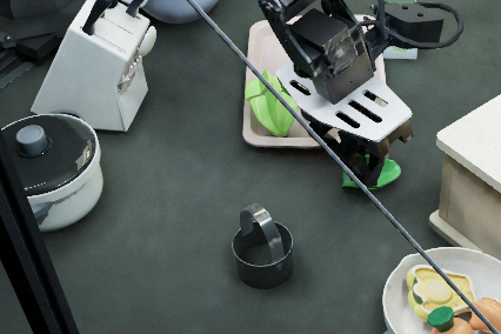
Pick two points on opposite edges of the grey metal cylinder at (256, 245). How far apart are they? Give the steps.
Actual size ≈ 5.3 cm
Endpoints: (232, 248), (292, 243)
Size in pixels = √((292 − 232)² + (248 − 243)²) = 60 px
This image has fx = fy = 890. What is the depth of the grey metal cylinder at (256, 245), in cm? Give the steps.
Depth = focal length × actual size ÷ size in pixels = 890 × 5.3 ÷ 60 = 78.6 cm
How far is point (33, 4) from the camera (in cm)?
104.8
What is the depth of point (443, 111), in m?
0.924
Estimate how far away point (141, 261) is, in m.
0.814
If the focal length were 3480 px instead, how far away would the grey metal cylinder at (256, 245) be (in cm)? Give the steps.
Depth = focal length × actual size ÷ size in pixels = 3480 × 5.3 ÷ 60 = 307.4 cm
